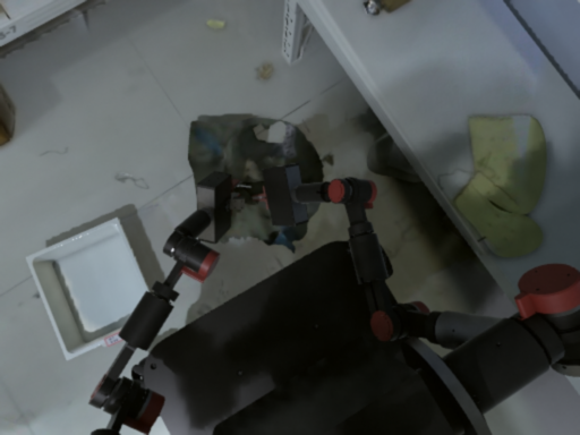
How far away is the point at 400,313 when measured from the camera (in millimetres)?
837

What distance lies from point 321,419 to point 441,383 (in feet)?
0.489

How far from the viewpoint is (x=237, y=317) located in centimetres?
93.2

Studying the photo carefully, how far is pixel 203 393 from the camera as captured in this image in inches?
35.72

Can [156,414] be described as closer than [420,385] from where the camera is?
No

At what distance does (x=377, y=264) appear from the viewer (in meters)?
0.842

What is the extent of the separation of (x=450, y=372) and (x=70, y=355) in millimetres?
979

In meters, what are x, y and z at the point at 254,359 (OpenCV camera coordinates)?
(-0.076, 0.303, 0.922)

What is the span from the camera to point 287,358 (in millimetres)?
927

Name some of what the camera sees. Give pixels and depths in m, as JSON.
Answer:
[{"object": "white plastic tray", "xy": [95, 289], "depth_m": 1.216}]

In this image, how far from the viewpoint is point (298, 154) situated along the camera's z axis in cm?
124.8

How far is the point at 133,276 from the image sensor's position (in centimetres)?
122.6

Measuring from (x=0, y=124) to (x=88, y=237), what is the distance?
44.4 centimetres

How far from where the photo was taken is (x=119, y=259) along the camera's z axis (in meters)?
1.230

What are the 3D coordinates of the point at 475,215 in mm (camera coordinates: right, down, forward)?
(403, -4, 942)

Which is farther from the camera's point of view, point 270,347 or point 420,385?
point 270,347

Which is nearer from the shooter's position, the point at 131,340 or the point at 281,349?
the point at 131,340

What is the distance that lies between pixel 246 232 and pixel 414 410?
2.471 feet
